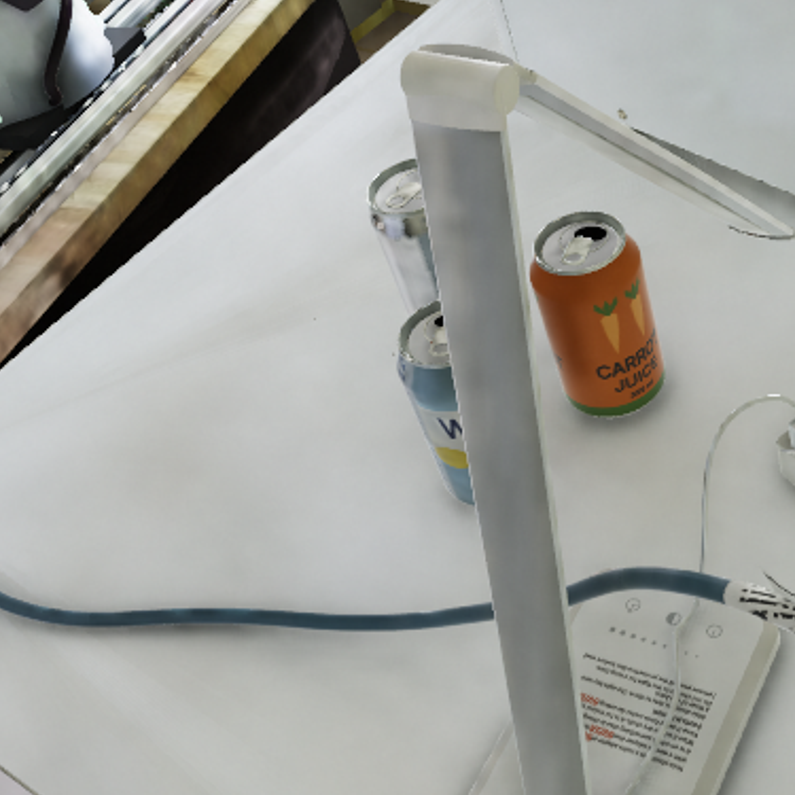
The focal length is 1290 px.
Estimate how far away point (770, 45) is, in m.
0.817
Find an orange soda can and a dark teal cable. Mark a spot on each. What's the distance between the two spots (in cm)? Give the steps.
Orange soda can: pixel (611, 299), depth ≈ 73.0 cm
Dark teal cable: pixel (37, 611), depth ≈ 77.7 cm
Difference in the image plane ≈ 39.0 cm
Depth difference = 77.7 − 73.0 = 4.7 cm
Distance = √(difference in the image plane² + depth difference²) = √(39.0² + 4.7²) = 39.3 cm
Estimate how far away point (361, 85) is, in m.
1.153
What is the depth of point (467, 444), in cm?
48.0
